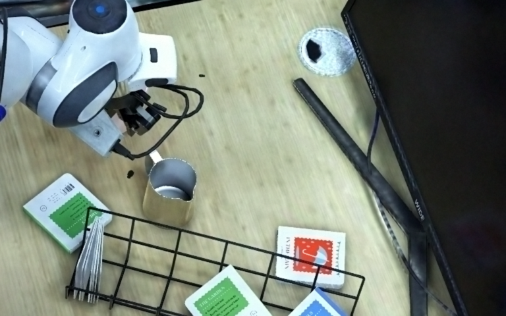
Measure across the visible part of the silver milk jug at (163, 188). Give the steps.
Actual size ≈ 7.3 cm
Opposite edges: (146, 188), (195, 190)
Apparent size = √((195 − 146)² + (190 − 188)²) = 49 px
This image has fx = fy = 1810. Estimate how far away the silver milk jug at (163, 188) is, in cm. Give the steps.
Depth = focal length × actual size ÷ apparent size = 1810 × 7.3 ÷ 49 = 269.7 cm
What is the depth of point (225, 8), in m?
2.889
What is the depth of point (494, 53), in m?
2.429
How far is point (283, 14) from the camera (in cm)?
289.6
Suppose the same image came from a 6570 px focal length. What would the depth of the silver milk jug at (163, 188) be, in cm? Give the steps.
Depth = focal length × actual size ÷ apparent size = 6570 × 7.3 ÷ 49 = 978.8 cm
